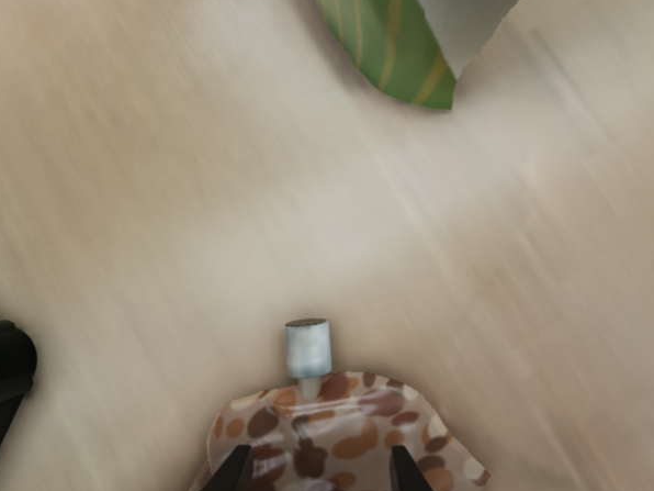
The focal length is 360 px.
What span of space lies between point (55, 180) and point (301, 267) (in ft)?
0.418

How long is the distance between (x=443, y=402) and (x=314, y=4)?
0.669 feet

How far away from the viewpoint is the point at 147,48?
183mm

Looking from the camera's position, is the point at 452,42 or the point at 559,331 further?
the point at 559,331

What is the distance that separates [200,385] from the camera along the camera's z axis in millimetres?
169

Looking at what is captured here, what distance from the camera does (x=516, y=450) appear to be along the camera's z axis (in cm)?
16.0

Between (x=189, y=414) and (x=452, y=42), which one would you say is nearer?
(x=452, y=42)

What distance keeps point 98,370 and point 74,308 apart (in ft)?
0.103

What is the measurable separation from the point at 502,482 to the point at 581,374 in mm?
60

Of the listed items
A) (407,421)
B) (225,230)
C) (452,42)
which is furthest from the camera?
(225,230)

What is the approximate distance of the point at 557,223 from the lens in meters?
0.166

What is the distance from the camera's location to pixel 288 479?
14.6 cm

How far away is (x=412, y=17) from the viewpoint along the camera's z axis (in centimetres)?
12.2

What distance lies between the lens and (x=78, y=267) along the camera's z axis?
177mm

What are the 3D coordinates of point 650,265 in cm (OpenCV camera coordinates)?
(15.2, 0.9, 16.2)

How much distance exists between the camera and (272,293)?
6.72 inches

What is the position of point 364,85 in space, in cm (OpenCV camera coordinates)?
(1.9, -8.0, 17.6)

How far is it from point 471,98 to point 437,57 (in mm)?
41

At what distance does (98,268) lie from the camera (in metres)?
0.176

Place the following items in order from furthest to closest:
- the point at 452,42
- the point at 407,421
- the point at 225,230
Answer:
the point at 225,230, the point at 407,421, the point at 452,42

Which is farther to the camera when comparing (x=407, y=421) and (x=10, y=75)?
(x=10, y=75)

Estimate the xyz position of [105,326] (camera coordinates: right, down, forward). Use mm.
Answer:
(-102, 37, 174)

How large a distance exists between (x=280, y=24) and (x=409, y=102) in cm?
7.8
